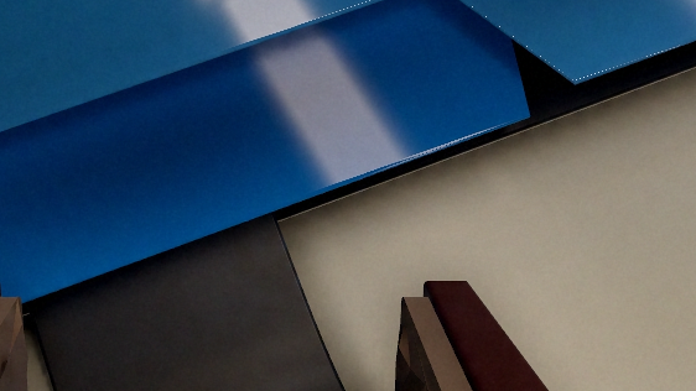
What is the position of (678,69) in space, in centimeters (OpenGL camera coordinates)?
(3.6, 1.4, -9.7)

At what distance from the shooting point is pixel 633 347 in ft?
0.302

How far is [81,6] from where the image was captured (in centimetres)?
8.9

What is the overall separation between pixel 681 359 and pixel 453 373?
0.043 metres

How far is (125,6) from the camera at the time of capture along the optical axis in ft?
0.291

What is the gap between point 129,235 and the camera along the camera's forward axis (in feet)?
0.270

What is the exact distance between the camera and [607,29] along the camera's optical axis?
0.089m

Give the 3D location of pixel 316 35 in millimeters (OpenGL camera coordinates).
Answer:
(-3, 17, -93)

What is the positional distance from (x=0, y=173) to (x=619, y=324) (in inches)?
2.57

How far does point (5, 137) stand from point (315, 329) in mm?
37

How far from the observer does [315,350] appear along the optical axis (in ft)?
0.283

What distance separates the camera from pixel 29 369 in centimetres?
8.7

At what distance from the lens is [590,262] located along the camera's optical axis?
9.6cm

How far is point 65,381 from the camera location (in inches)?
3.27

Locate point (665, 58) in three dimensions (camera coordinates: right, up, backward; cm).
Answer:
(3.5, 1.5, -9.8)

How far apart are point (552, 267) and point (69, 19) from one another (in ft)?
0.189
